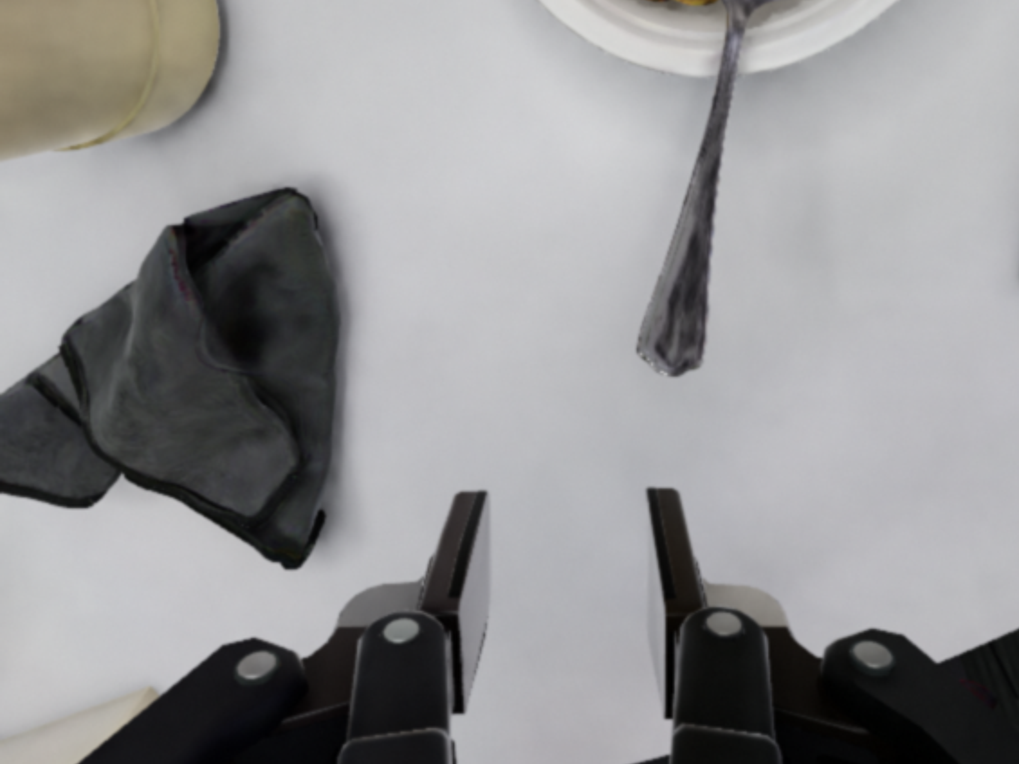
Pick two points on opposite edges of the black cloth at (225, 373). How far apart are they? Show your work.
Physical span ≈ 12.4 cm
Edges: (48, 359), (337, 382)
Span in the image = √((337 - 48)² + (382 - 359)²) = 290 px
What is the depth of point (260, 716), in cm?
9.9
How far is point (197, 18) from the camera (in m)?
0.288
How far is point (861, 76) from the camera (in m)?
0.301
